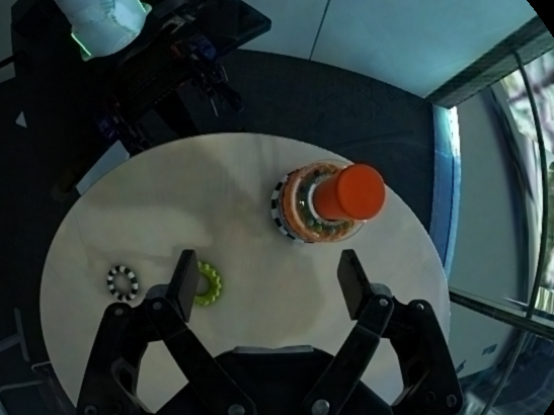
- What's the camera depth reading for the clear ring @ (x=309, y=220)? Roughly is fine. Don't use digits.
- Twenty-two centimetres.
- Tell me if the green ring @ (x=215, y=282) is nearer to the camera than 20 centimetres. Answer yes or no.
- No.
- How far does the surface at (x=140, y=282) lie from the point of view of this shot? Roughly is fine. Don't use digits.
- Thirty-two centimetres.
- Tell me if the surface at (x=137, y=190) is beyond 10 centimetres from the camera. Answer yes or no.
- Yes.
